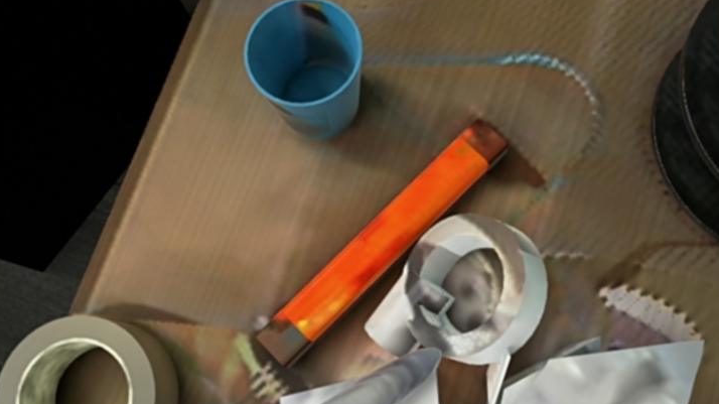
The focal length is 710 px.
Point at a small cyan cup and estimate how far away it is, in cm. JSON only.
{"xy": [322, 52], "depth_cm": 53.3}
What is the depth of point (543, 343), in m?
0.497
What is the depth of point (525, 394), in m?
0.409
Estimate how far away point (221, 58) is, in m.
0.561
